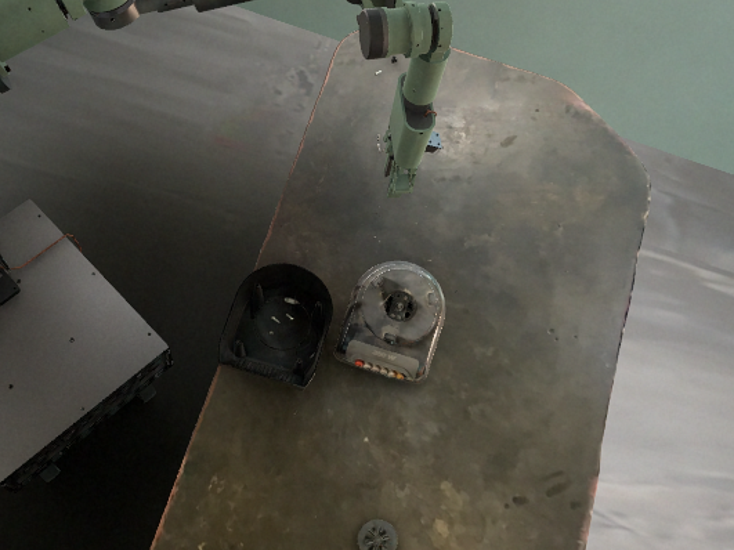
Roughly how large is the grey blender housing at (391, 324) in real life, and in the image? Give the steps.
Physical size ~ 17.4 cm
Edge pixels: (376, 374), (411, 262)
Size in the image = sqrt((411 - 376)**2 + (374 - 262)**2) = 117 px
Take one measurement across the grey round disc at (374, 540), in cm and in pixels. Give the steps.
Physical size ~ 5.9 cm
Edge pixels: (356, 540), (397, 540)
Size in the image = 397 - 356 = 41 px
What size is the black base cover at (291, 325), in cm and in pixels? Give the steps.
Physical size ~ 15.4 cm
Edge pixels: (230, 307), (325, 336)
Size in the image = sqrt((325 - 230)**2 + (336 - 307)**2) = 99 px
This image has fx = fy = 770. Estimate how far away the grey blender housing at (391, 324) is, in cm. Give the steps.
Distance = focal length * physical size / size in the image = 770 * 17.4 / 117 = 114.5 cm
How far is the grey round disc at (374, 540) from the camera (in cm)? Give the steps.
Distance = focal length * physical size / size in the image = 770 * 5.9 / 41 = 110.8 cm
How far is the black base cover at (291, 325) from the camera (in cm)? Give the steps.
Distance = focal length * physical size / size in the image = 770 * 15.4 / 99 = 119.8 cm
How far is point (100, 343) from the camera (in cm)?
198.5
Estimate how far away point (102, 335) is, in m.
1.993
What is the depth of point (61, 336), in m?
1.982
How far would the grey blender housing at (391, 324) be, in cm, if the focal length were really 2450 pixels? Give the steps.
Distance = focal length * physical size / size in the image = 2450 * 17.4 / 117 = 364.4 cm
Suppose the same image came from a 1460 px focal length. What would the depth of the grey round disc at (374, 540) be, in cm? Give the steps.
Distance = focal length * physical size / size in the image = 1460 * 5.9 / 41 = 210.1 cm
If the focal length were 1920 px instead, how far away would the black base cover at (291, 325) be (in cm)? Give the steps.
Distance = focal length * physical size / size in the image = 1920 * 15.4 / 99 = 298.7 cm
